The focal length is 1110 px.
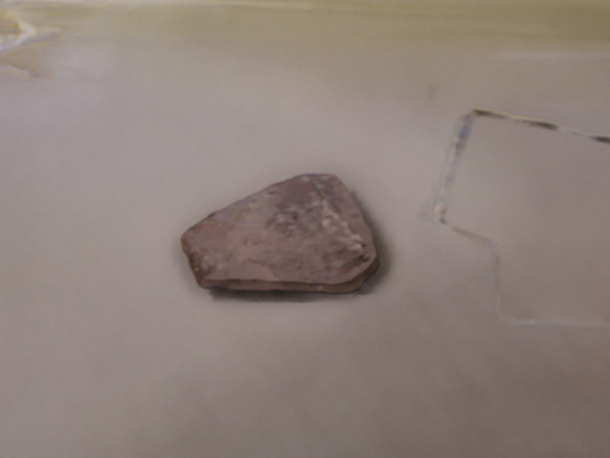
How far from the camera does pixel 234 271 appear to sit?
376 mm

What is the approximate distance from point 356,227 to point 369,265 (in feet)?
0.05

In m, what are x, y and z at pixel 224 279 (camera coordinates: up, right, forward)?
(-0.017, -0.027, 0.374)

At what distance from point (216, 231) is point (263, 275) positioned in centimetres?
2.4

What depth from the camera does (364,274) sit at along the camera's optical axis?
1.235 feet

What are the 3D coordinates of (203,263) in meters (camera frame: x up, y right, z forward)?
(-0.012, -0.034, 0.377)

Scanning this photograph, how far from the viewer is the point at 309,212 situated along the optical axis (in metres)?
0.39

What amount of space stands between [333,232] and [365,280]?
20 mm

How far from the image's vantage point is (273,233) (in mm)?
383

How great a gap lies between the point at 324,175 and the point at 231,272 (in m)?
0.05

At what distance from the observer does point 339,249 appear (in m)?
0.38

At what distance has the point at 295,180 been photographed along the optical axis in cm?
39.8

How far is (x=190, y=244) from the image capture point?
15.01 inches

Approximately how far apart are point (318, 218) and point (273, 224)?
16 mm

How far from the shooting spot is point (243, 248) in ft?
1.25

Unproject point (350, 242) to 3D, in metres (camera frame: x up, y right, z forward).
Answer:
(-0.005, 0.016, 0.381)

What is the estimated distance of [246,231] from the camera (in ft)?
1.26
